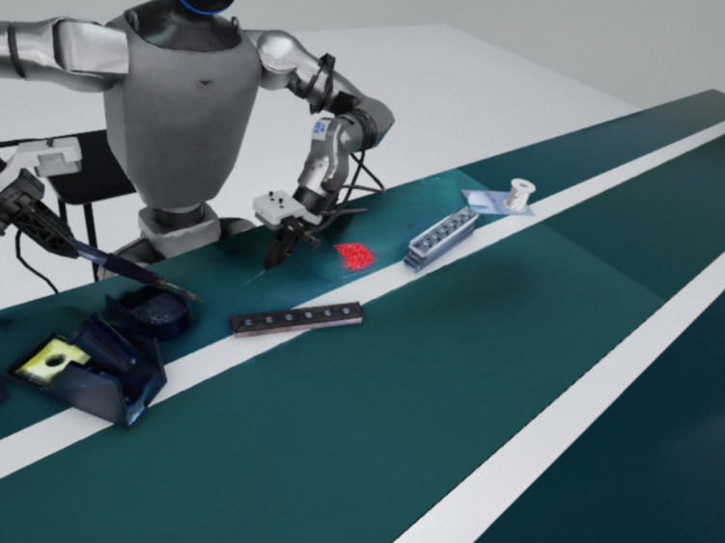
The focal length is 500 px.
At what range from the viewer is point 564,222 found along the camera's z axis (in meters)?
1.13

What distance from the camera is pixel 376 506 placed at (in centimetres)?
56.1

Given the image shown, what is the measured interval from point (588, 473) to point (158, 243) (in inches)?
30.61

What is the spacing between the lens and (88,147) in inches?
63.74

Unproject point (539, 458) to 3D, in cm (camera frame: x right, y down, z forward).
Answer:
(22.9, 24.3, 64.2)

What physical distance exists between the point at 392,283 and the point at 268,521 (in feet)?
1.45

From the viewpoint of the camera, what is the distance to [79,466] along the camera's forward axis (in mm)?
542

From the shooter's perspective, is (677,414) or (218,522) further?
(677,414)

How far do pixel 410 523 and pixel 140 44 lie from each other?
0.67 meters

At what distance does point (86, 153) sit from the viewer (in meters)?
1.59

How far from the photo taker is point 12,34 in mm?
583

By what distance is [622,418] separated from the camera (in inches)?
28.20

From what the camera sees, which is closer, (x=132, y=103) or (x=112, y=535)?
(x=112, y=535)

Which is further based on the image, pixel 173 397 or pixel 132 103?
pixel 132 103

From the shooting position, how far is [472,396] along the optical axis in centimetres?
70.3

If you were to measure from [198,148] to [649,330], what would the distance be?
2.708 ft

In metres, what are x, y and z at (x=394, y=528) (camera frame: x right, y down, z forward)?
(0.035, 0.283, 0.546)
